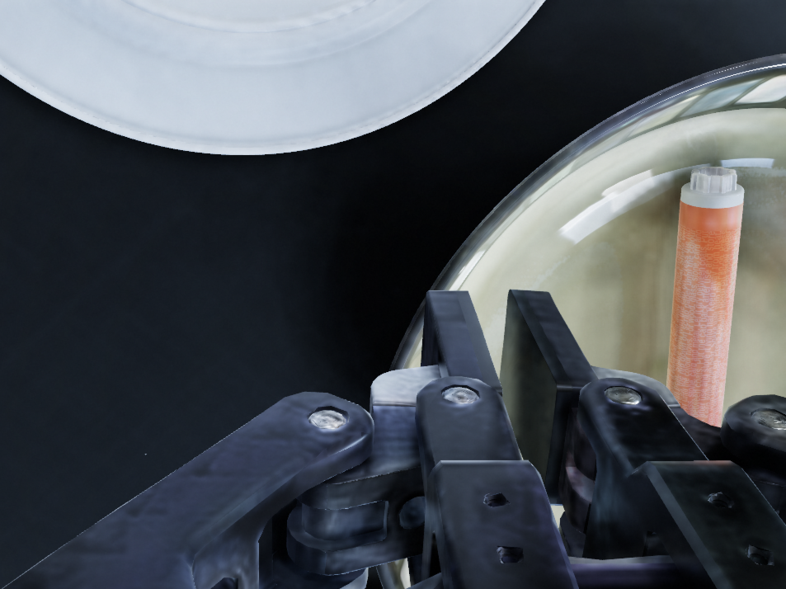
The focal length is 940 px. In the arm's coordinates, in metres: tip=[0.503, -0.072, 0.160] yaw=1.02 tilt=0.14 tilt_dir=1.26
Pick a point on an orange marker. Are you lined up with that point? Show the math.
Orange marker: pixel (701, 388)
Where the gripper would land: (382, 196)
Gap right in the image ≈ 0.087 m
Gap up in the image ≈ -0.046 m
Image right, in the arm's axes = (cos(yaw), sin(yaw)) = (cos(1.02), sin(1.02)) = (0.523, 0.852)
Image up, in the arm's axes = (-sin(yaw), cos(yaw)) = (-0.852, 0.523)
Move = gap right × image right + gap up × image up = 0.087 × (0.523, 0.852) + (-0.046) × (-0.852, 0.523) = (0.085, 0.050) m
Target = tip + move = (0.503, -0.072) + (0.085, 0.050) = (0.588, -0.022) m
Distance to move = √(0.085² + 0.050²) = 0.099 m
Lined up (within 0.02 m)? 0.099 ≥ 0.02, so no
